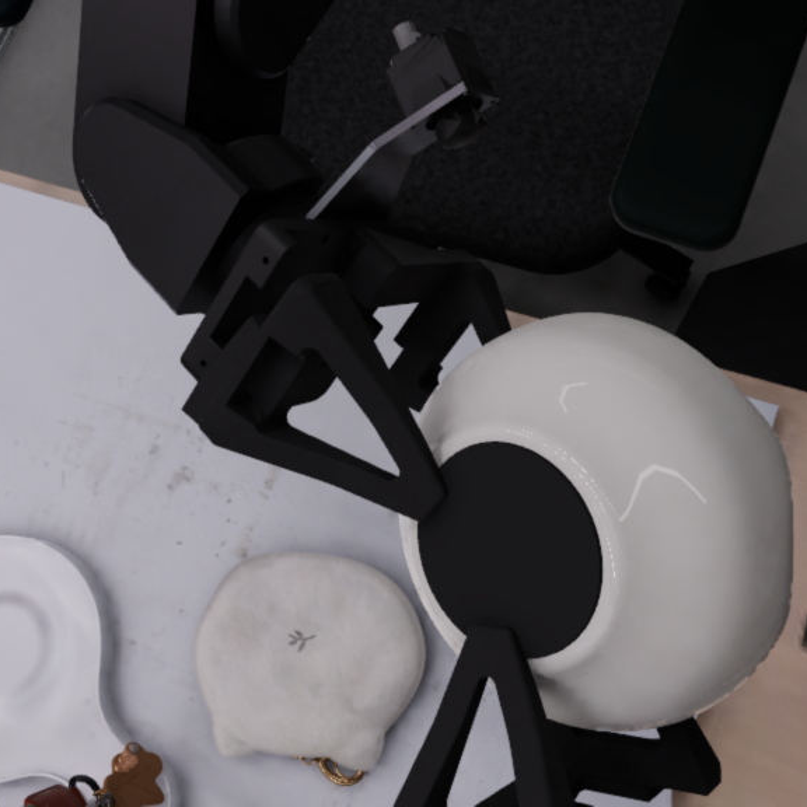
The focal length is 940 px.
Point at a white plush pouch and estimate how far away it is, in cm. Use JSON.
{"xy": [265, 626], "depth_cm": 61.0}
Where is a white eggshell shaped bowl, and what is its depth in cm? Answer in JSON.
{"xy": [604, 482], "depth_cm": 25.9}
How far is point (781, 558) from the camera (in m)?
0.273
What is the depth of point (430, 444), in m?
0.302
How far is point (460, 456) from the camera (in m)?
0.285
